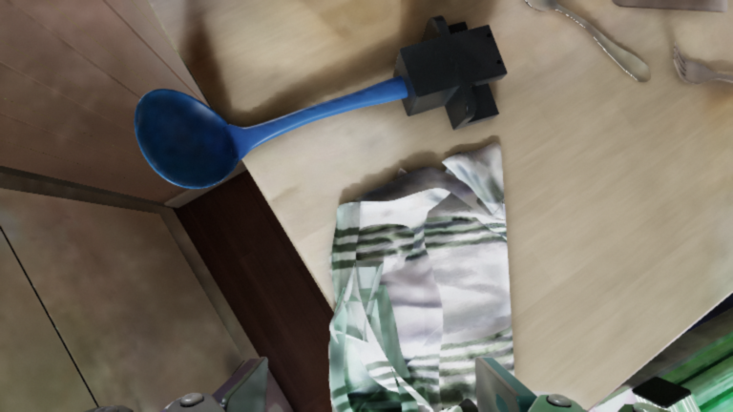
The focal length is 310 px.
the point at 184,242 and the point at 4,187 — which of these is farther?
the point at 184,242

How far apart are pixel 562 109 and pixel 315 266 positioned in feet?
0.988

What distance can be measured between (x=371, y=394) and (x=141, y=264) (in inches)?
31.23

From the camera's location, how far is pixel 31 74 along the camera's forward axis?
0.449 m

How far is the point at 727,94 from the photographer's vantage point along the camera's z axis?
34.2 centimetres

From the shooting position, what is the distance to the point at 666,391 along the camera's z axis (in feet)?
1.114

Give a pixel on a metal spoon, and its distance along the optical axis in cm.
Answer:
(630, 64), 33.1 cm

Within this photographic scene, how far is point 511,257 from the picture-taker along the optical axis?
297 millimetres

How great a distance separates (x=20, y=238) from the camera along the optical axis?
530mm

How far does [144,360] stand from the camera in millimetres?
627

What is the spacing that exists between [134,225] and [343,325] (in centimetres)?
87.3

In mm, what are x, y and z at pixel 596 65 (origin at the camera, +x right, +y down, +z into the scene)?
(249, -153, 332)

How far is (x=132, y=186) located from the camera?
86.6cm

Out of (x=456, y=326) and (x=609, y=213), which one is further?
(x=609, y=213)

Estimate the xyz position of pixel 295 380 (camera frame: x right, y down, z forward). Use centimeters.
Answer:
(-26.1, 63.8, 112.0)

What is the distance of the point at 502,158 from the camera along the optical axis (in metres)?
0.309

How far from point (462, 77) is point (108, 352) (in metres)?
0.737

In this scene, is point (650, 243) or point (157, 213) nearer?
point (650, 243)

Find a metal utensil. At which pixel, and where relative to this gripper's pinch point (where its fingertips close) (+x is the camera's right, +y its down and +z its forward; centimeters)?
(697,73), offset (36.3, -22.0, 20.0)
